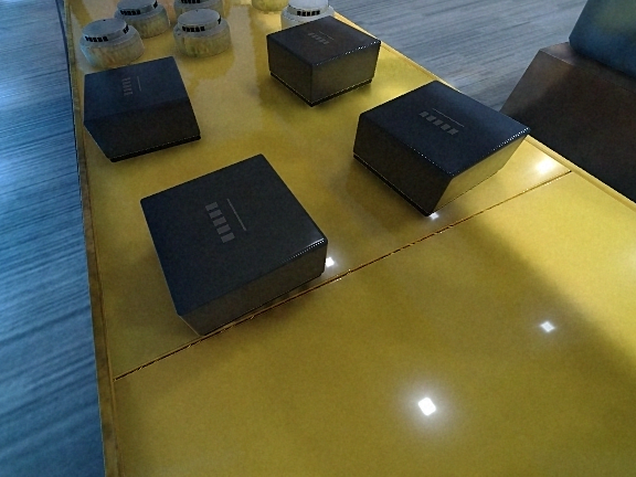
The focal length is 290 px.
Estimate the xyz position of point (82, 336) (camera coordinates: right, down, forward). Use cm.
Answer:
(-37.1, 15.3, 41.2)

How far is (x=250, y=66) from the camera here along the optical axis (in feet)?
1.502

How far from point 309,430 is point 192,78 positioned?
48.5 centimetres

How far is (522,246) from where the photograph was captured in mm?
283

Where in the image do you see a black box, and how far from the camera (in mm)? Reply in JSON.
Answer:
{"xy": [305, 54], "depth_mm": 363}

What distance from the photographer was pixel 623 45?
1.784 feet

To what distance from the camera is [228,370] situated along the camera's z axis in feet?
0.670

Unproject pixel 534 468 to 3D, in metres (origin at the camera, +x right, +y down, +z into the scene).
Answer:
(0.127, 0.138, 0.190)

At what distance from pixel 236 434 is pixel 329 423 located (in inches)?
2.40

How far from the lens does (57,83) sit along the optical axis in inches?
31.99

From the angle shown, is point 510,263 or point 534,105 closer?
point 510,263

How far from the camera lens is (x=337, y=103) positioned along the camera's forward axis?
1.330 ft

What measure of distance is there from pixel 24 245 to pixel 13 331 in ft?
0.583

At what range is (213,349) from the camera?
8.33 inches

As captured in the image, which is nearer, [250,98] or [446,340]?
[446,340]

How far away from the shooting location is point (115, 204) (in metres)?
0.284

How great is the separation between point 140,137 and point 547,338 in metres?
0.423

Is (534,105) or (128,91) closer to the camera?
(128,91)
